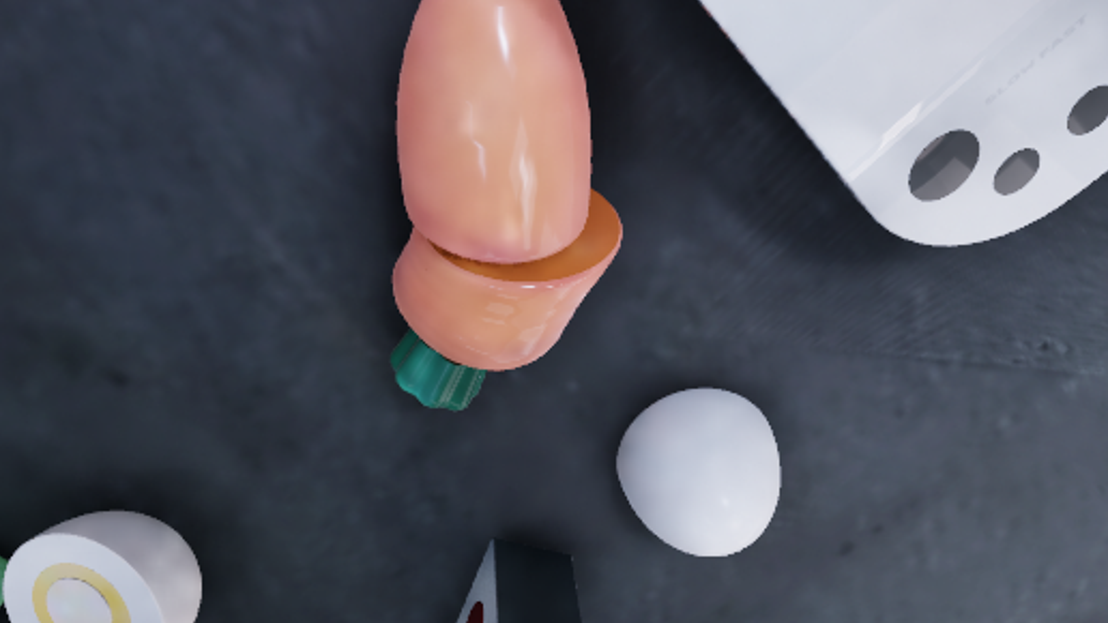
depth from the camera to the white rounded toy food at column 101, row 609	18.8 centimeters
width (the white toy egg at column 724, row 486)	3.6 centimeters
